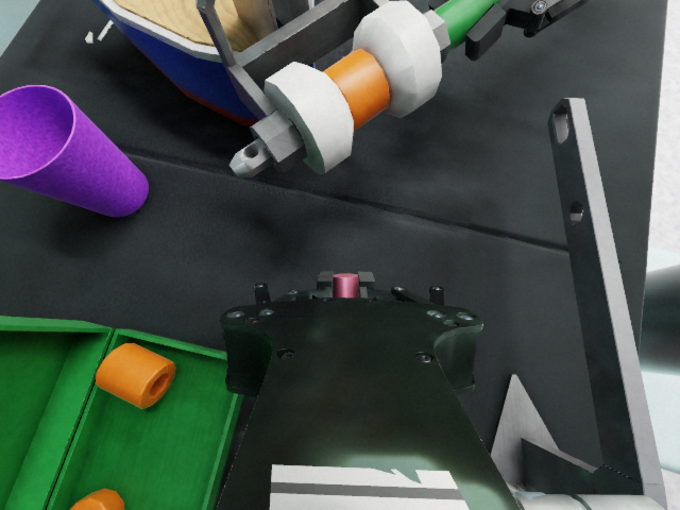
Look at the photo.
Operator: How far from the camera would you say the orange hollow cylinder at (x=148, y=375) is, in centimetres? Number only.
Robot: 18.8
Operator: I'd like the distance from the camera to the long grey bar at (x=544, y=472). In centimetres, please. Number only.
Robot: 17.2
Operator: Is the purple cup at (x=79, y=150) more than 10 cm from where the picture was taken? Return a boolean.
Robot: true
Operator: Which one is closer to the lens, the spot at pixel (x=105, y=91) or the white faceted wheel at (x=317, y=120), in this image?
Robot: white faceted wheel at (x=317, y=120)
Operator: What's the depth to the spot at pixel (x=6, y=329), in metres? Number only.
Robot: 0.148
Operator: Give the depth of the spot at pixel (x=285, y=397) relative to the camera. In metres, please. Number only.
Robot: 0.064
